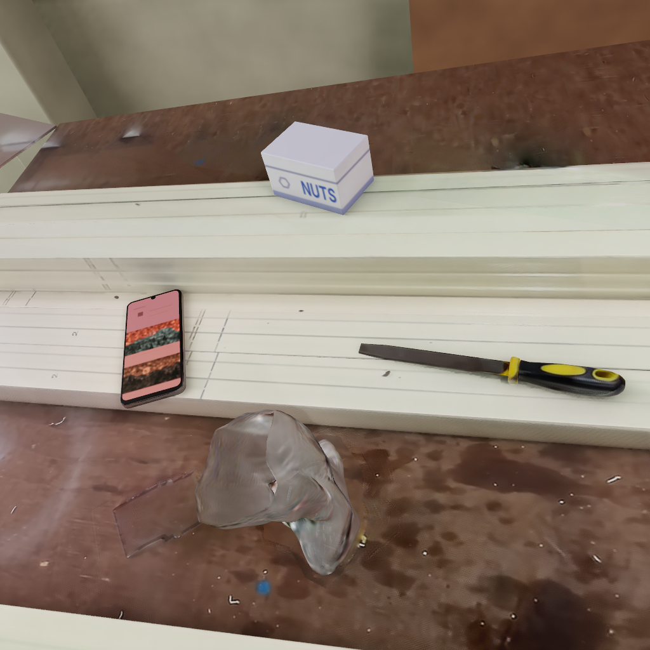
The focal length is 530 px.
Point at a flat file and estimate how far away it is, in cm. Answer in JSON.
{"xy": [585, 381], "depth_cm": 49.4}
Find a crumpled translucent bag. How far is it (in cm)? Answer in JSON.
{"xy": [254, 451], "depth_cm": 52.1}
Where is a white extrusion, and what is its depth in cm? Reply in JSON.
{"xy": [626, 192], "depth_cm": 67.0}
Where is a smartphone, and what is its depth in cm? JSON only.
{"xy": [152, 325], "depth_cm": 66.7}
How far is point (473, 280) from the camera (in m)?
0.59
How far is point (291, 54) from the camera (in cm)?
157.9
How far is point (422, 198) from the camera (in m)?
0.74
